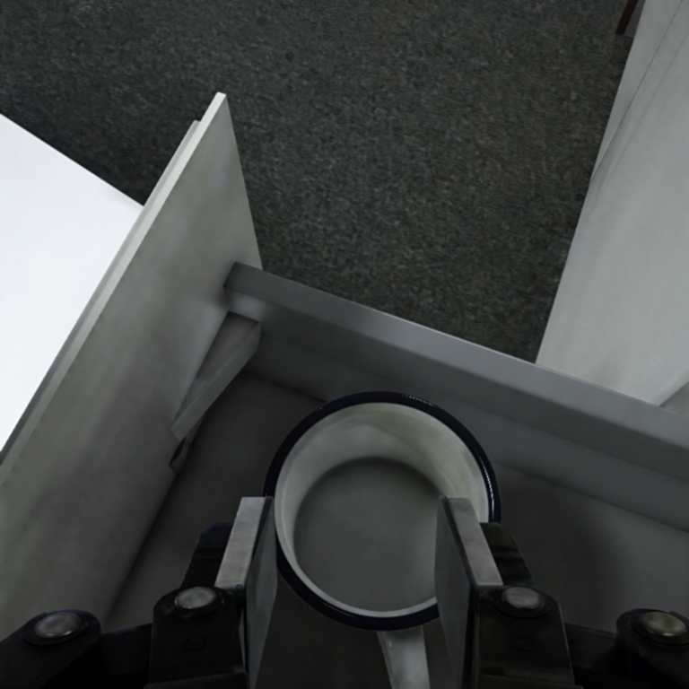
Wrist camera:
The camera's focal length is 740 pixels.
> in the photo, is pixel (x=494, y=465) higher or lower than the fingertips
Higher
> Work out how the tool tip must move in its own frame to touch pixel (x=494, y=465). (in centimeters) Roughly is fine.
Right: 7 cm; down: 7 cm; forward: 21 cm
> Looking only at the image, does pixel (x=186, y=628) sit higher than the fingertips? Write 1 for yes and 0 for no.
0
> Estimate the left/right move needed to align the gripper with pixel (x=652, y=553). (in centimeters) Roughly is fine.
Right: 15 cm
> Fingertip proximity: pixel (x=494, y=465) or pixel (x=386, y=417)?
Pixel (x=386, y=417)
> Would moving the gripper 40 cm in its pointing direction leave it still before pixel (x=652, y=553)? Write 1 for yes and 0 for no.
0
